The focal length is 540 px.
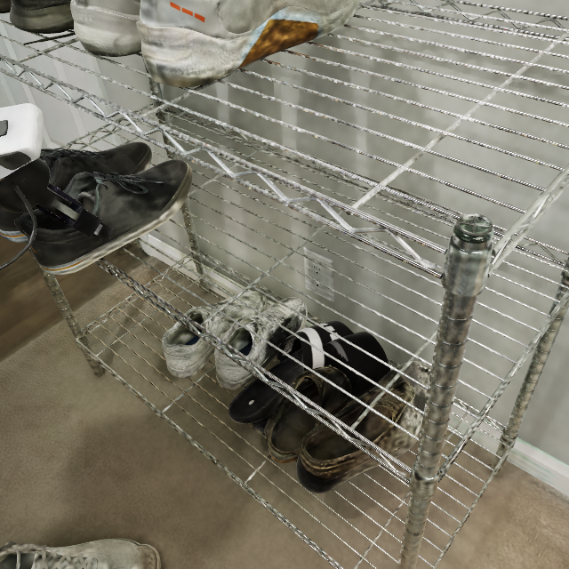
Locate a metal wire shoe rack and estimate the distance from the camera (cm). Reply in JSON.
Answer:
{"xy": [465, 252], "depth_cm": 32.2}

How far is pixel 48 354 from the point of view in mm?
1449

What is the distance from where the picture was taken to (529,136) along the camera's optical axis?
1.361 ft

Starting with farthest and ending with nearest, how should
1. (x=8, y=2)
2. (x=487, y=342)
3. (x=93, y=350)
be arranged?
(x=93, y=350)
(x=487, y=342)
(x=8, y=2)

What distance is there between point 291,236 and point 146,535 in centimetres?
68.3

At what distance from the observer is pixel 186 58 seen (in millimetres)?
502

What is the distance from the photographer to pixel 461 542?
3.381 ft

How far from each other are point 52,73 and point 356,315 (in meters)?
1.071

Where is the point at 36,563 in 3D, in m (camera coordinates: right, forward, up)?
(-0.437, 0.956, -0.490)

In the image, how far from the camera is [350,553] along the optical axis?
1030 mm

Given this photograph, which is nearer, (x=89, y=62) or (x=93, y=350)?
(x=89, y=62)

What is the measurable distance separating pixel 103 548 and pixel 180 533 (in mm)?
147

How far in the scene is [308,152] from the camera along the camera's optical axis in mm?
1021

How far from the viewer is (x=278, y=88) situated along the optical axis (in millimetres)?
978

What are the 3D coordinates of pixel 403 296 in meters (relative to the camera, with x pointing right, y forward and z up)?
(0.236, 1.080, -0.024)

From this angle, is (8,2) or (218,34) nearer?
(218,34)

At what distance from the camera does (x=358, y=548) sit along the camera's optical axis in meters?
1.036

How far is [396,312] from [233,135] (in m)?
0.488
